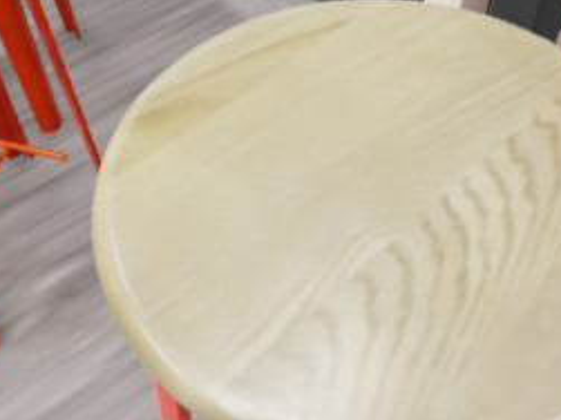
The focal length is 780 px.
Measured from the camera, pixel (474, 389) is three hundred sixty-seven millimetres away.
Pixel (224, 300) is at a depth of three hundred ninety-eight millimetres.
Measured in 3D, the distance from pixel (121, 302) to pixel (474, 389) is one hundred seventy-seven millimetres.
Pixel (314, 23) and pixel (90, 258) sit about eight hundred six millimetres from each other.
The Euclidean distance from pixel (224, 300) to pixel (206, 246) measures thirty-five millimetres.
Compared with pixel (206, 246), pixel (90, 258) is farther from the lens by eight hundred twenty-one millimetres.
